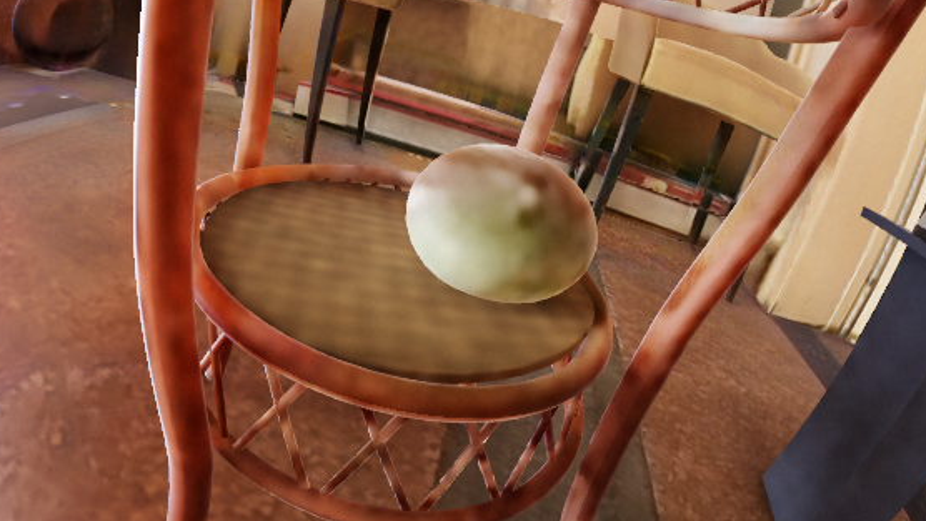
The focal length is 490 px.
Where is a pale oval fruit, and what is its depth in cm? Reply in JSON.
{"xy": [500, 222], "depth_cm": 24.4}
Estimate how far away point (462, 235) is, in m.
0.246
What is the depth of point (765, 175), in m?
0.196
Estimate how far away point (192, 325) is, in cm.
16.4
